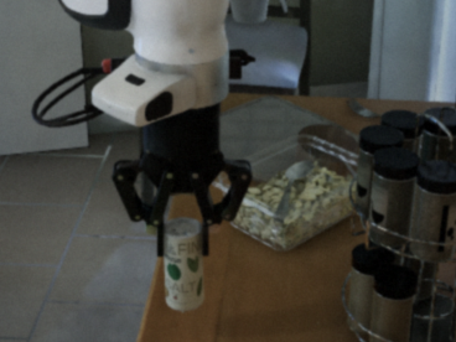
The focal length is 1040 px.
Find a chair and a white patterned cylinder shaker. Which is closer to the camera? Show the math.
Chair: pixel (278, 73), depth ≈ 275.1 cm
White patterned cylinder shaker: pixel (185, 263), depth ≈ 106.3 cm
Comparison: 106.3 < 275.1
Closer: white patterned cylinder shaker
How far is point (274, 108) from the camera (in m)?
1.61
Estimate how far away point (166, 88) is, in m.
0.93
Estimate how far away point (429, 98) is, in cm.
265.3
